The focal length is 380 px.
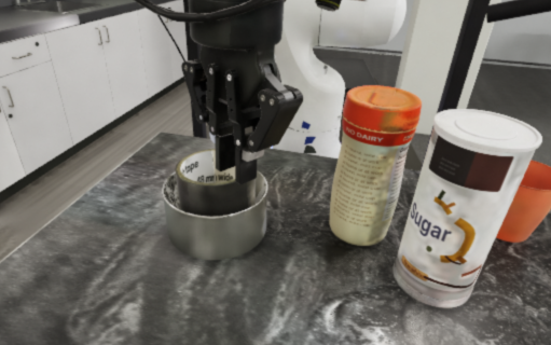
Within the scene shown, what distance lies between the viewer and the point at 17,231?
1864 millimetres

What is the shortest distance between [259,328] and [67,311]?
179 millimetres

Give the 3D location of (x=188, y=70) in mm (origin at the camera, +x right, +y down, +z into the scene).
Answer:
(-82, -96, 357)

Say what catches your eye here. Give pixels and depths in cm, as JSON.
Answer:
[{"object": "container", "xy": [382, 142], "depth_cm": 37.2}, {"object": "silver round tin", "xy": [214, 232], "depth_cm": 38.9}, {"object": "white canister", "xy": [465, 204], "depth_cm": 31.3}]

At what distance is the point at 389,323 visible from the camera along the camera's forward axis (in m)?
0.353

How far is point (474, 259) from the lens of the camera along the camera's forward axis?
0.342 meters

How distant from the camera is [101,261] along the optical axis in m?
0.402

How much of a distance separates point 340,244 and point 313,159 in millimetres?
206

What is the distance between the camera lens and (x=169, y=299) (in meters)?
0.364

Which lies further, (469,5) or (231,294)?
(469,5)

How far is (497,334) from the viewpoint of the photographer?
1.149 feet

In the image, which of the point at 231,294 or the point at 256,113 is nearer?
the point at 256,113

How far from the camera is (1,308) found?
0.343 metres

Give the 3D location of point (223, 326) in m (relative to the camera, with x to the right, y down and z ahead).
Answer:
(-0.047, 0.139, 0.341)

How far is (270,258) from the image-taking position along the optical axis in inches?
16.52

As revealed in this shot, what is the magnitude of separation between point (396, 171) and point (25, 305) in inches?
15.11

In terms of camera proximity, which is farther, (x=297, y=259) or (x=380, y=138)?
(x=297, y=259)

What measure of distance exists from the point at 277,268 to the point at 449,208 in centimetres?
18.0
